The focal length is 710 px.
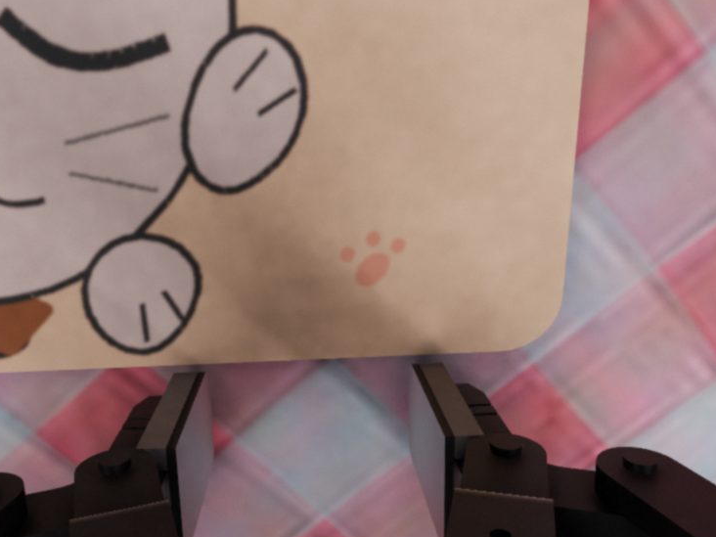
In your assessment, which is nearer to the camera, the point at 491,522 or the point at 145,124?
the point at 491,522

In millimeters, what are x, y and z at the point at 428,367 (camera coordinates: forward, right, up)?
(148, 15, -20)

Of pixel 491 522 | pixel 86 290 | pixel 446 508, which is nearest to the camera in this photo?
pixel 491 522

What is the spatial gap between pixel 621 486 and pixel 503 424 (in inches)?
1.25

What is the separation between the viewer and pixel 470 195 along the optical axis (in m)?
0.140

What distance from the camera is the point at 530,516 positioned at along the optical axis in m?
0.085

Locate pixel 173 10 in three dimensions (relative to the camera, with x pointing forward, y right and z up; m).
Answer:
(0.124, -0.033, 0.046)

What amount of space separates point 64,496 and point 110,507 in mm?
17

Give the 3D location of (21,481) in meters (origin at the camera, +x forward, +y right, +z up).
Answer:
(0.103, -0.050, -0.032)

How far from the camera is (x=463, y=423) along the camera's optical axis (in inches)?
4.85

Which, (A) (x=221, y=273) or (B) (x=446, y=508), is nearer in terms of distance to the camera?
(B) (x=446, y=508)

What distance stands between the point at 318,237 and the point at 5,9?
0.070 metres

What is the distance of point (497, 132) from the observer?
0.136 m

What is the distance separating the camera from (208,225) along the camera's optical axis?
138mm

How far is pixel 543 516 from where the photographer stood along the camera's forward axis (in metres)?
0.085

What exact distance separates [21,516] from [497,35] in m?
0.111

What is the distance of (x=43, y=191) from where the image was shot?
0.438ft

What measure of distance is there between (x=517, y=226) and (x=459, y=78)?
3.2 centimetres

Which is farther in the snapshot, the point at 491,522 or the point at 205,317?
the point at 205,317

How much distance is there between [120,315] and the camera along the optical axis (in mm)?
144

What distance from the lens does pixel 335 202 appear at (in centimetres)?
13.9

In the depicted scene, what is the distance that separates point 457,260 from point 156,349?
0.065 meters

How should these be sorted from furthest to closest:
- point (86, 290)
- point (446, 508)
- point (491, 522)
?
point (86, 290)
point (446, 508)
point (491, 522)
